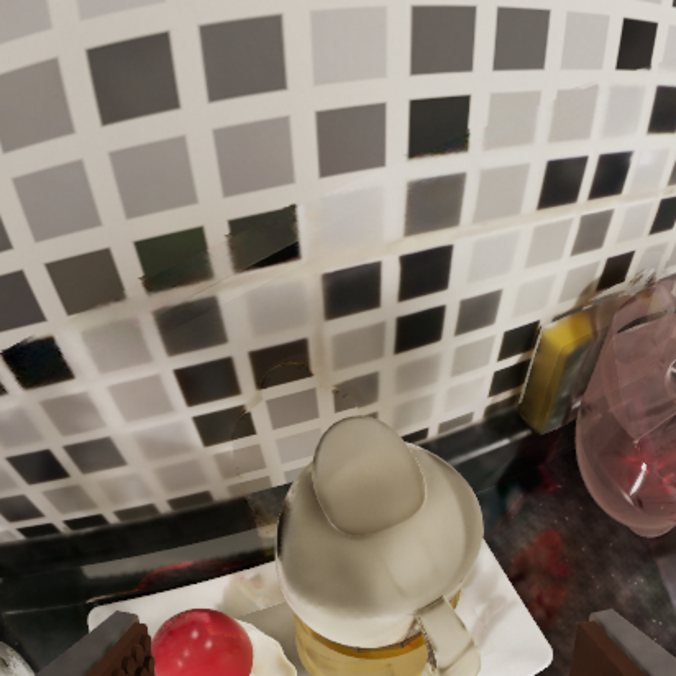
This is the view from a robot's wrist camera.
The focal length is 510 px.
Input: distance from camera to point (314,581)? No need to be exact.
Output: From where the picture was taken, point (314,581) is about 12 cm away.
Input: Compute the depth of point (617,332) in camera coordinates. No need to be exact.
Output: Seen from the camera, point (617,332) lies at a depth of 25 cm.
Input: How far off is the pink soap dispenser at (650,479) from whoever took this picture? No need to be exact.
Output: In camera coordinates, the pink soap dispenser at (650,479) has a depth of 22 cm.
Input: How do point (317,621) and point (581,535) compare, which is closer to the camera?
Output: From the camera's viewpoint, the closer of point (317,621) and point (581,535) is point (317,621).
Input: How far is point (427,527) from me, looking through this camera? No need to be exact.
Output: The picture puts point (427,527) at a depth of 13 cm.
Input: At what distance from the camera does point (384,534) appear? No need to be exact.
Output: By my estimate, point (384,534) is 13 cm from the camera.
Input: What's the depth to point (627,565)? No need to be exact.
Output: The distance between the lens and point (627,565) is 28 cm.
